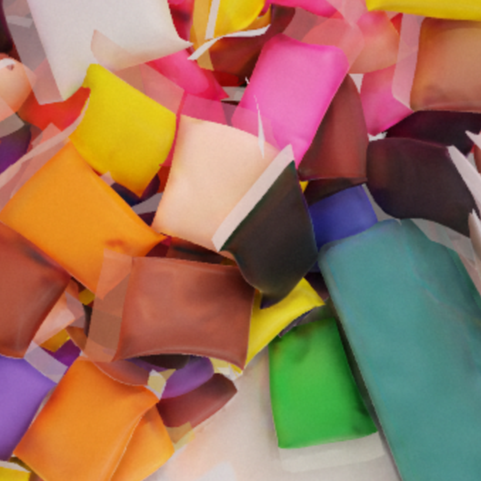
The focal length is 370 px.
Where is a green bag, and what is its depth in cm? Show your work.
Pixel: (311, 415)
Endpoints: (271, 408), (357, 387)
Size in pixels = sqrt((357 - 271)^2 + (408 - 387)^2) = 89 px
Actual size ≈ 4.6 cm
Depth = focal length * actual size / size in pixels = 370 * 4.6 / 89 = 19.1 cm
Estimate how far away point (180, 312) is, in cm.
16.2
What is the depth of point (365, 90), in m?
0.19
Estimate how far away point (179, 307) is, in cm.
16.3
